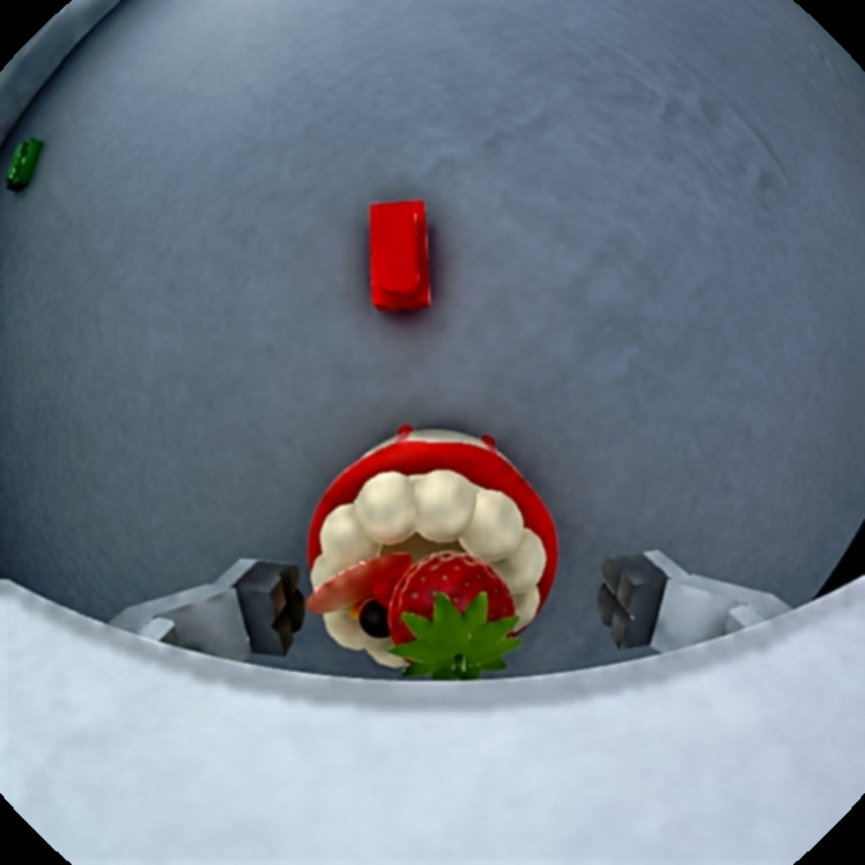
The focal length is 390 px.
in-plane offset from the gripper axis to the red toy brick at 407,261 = left: 1.2 cm, up: 8.2 cm
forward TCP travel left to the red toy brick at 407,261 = 1.9 cm
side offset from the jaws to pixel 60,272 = left: 18.0 cm
